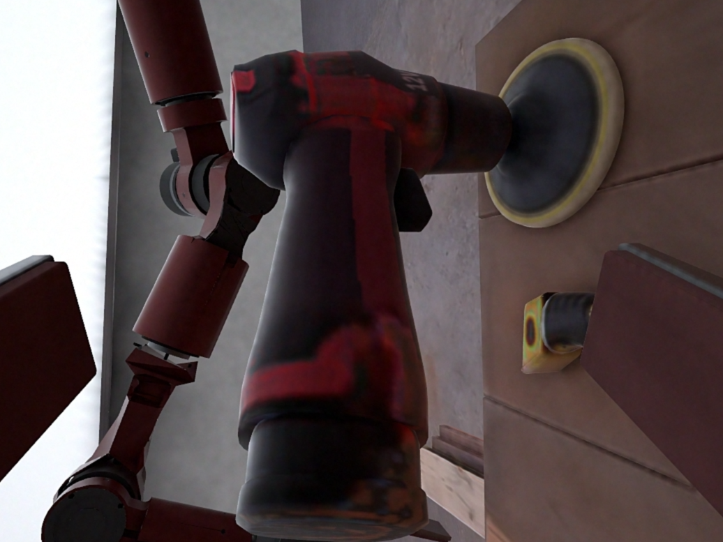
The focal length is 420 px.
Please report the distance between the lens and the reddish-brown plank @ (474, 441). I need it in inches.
About 25.6 in

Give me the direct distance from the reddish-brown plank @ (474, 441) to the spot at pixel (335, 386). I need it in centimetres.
About 62.4 cm

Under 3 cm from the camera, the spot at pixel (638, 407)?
No

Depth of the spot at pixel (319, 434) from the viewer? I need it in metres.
About 0.092 m

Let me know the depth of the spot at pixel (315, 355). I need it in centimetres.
About 10.1 cm

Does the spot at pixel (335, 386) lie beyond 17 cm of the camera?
No

